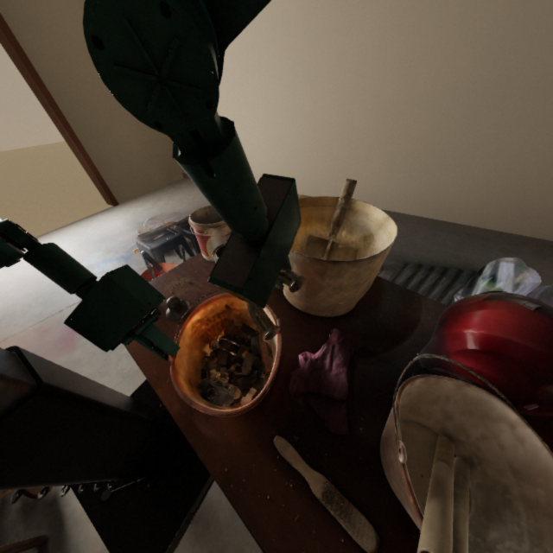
1. For this image, determine the depth of point (193, 402). (Unit: m) Roughly is fine. Number only.
0.32
2. Figure out whether the purple cloth seen at (325, 382) or point (302, 304) is nearer the camera.
purple cloth seen at (325, 382)
3. From the purple cloth seen at (325, 382), how far is the wooden wire brush seen at (353, 525) in m? Roughly is fine. Number only.
0.22
4. Now find how far the bent metal pipe seen at (261, 323) is from the beige pipe seen at (432, 542). (Unit: m) Roughly is fine. Number only.
0.31
5. Determine the additional camera distance of the wooden wire brush seen at (353, 525) over the beige pipe seen at (432, 542). (Unit: m) Roughly is fine. Number only.
0.14
6. Is point (349, 402) in front of the bent metal pipe seen at (261, 323), as seen from the camera? Write 1 for yes and 0 for no.
0
